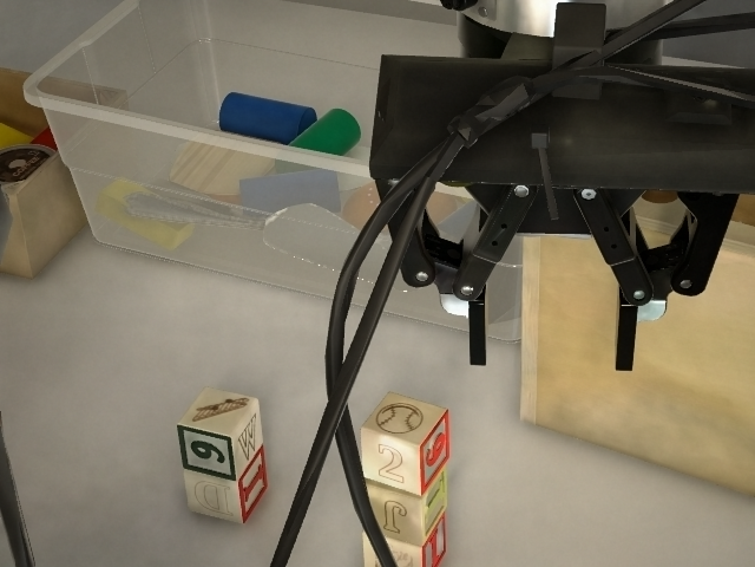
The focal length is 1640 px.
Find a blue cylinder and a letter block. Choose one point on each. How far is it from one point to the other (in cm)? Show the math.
Blue cylinder: pixel (254, 109), depth: about 108.9 cm
Letter block: pixel (419, 512), depth: about 74.5 cm
Offset across the image: about 24.1 cm
Depth offset = 108.9 - 74.5 = 34.4 cm
Distance = sqrt(offset across the image^2 + depth offset^2) = sqrt(24.1^2 + 34.4^2) = 42.0 cm
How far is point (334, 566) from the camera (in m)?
0.793
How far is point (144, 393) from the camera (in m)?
0.905
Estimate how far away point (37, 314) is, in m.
0.968
